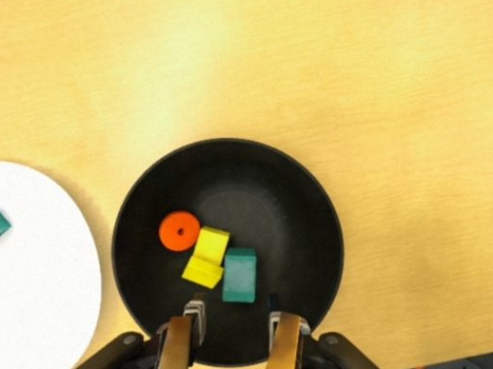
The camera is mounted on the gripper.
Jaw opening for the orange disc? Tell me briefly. About 3.6cm across.
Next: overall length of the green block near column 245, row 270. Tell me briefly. close to 4.6cm
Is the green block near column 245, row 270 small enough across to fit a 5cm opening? yes
